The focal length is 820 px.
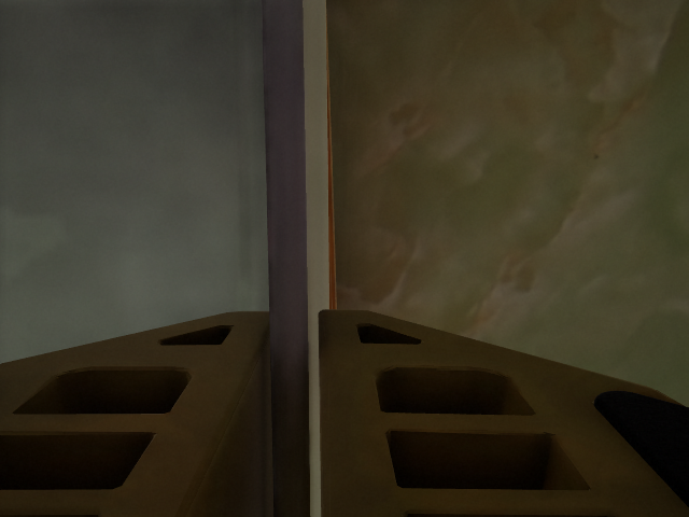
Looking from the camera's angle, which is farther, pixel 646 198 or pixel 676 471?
pixel 646 198

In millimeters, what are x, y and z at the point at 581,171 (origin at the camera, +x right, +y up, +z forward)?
(61, 22, 209)

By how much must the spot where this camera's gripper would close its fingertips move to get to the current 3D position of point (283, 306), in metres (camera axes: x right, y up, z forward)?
(-0.001, 0.007, -0.020)

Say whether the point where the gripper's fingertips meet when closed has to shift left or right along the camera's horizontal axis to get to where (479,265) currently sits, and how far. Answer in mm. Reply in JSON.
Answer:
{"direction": "right", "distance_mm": 40}

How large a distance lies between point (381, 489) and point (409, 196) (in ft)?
0.579

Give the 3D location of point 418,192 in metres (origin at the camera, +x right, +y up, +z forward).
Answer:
(0.020, 0.018, 0.217)

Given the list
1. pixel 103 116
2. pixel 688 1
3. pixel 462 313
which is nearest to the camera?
pixel 103 116

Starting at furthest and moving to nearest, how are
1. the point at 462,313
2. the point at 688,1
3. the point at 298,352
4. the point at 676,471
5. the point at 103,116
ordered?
the point at 462,313 → the point at 688,1 → the point at 103,116 → the point at 298,352 → the point at 676,471

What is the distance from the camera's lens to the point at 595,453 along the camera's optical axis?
4.9 centimetres

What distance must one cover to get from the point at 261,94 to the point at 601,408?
0.088 meters

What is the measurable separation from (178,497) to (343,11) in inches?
7.27

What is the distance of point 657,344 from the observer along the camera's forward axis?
0.214 meters

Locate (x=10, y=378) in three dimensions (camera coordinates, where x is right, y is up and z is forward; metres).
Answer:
(-0.025, -0.009, 0.062)

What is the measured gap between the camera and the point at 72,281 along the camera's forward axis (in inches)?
5.63

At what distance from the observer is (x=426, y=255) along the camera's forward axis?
220 millimetres

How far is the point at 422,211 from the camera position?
218mm

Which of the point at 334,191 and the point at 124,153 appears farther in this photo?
the point at 334,191

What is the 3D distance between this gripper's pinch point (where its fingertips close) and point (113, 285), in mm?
63

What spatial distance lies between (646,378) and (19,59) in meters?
0.169

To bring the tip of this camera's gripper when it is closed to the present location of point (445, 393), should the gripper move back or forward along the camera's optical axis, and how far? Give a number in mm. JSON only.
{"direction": "back", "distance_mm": 23}

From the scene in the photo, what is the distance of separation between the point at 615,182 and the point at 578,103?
2.2cm

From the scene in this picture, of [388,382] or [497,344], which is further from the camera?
[497,344]

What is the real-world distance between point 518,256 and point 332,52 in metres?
0.073

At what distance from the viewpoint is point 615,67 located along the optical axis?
203 mm

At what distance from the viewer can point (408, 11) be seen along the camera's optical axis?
0.209 m

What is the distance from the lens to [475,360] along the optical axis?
0.067 meters

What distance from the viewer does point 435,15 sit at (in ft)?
0.682
